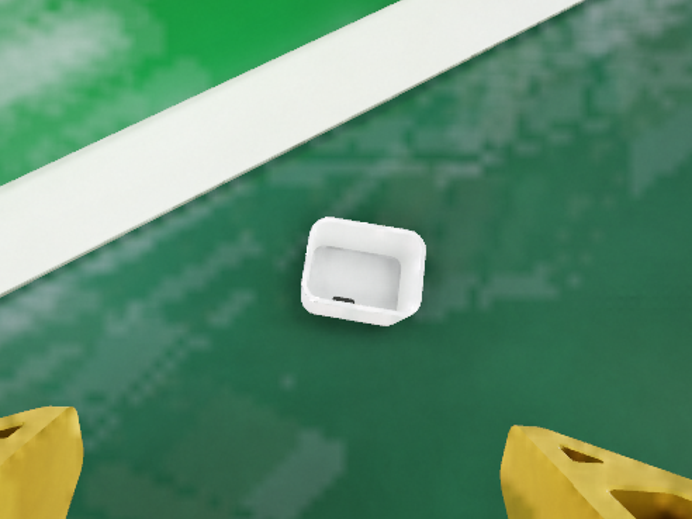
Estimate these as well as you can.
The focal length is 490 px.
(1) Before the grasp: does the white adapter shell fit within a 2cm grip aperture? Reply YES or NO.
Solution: NO
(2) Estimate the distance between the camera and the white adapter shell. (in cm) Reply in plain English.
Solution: I'd say 19.0cm.
